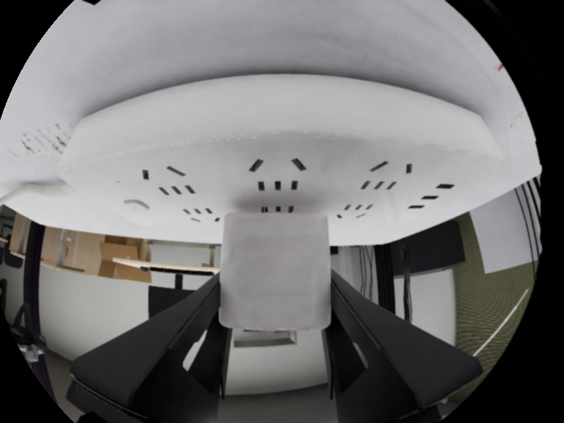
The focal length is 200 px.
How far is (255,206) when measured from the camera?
9.6 centimetres

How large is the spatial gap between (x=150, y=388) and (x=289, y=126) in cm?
7.1

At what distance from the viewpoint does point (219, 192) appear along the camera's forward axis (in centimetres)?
8.1

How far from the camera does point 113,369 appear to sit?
2.3 centimetres

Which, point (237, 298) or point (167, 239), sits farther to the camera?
point (167, 239)

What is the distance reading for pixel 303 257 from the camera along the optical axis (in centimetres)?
7.9

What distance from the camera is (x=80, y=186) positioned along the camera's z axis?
6.3cm

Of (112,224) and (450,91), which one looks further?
(112,224)

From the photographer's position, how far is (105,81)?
4.7cm

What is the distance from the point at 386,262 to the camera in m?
1.131

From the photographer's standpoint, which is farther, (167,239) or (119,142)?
(167,239)

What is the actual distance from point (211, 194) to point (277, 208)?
0.036 meters

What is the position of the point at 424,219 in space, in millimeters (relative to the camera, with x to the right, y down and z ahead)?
(205, 12, 243)

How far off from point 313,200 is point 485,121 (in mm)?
113

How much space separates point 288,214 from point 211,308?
0.048 m

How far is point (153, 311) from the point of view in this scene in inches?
49.95

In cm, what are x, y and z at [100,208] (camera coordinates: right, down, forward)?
(-20.1, -0.4, 16.3)
